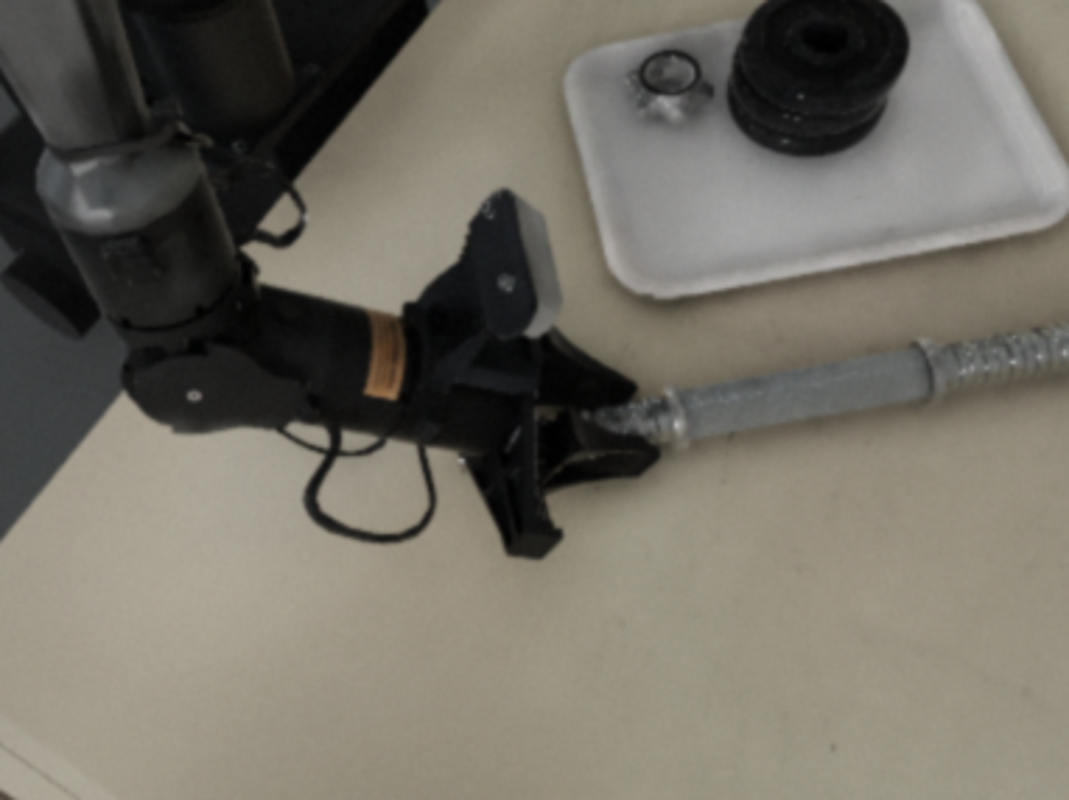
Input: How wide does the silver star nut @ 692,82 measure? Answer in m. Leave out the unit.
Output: 0.044
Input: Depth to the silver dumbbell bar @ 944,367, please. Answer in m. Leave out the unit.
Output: 0.532
